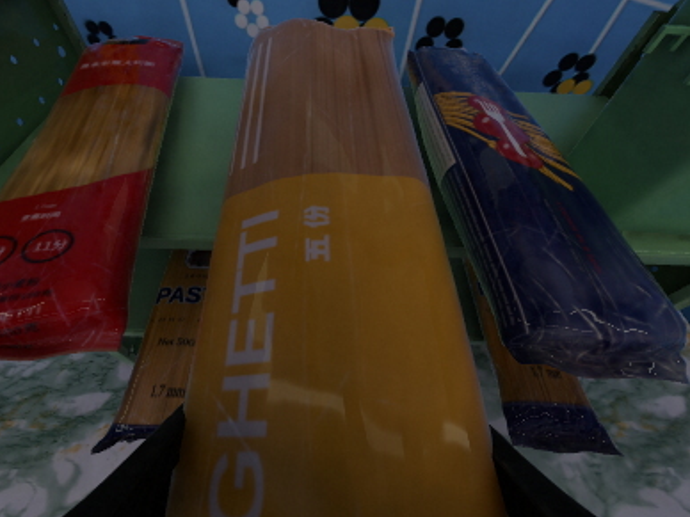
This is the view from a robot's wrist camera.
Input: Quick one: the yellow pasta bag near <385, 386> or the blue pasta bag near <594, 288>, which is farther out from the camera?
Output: the blue pasta bag
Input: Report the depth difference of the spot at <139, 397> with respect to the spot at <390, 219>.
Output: about 13.0 cm
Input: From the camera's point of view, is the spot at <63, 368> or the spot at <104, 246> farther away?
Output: the spot at <63, 368>
